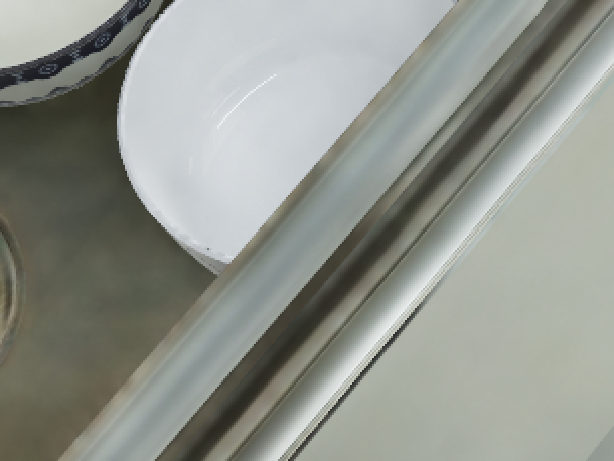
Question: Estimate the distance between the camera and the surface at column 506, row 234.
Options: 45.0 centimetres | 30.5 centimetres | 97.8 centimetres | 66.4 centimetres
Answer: 97.8 centimetres

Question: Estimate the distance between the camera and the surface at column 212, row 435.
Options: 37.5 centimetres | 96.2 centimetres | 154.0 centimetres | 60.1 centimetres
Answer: 96.2 centimetres

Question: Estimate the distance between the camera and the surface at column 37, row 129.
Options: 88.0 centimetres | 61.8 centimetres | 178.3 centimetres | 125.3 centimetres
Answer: 125.3 centimetres

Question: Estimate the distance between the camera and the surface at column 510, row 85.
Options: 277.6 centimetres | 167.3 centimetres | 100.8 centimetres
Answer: 100.8 centimetres

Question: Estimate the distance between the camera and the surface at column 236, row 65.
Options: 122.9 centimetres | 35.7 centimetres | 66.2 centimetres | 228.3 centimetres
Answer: 122.9 centimetres

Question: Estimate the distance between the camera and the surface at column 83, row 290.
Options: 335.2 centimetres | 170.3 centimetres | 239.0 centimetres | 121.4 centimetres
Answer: 121.4 centimetres

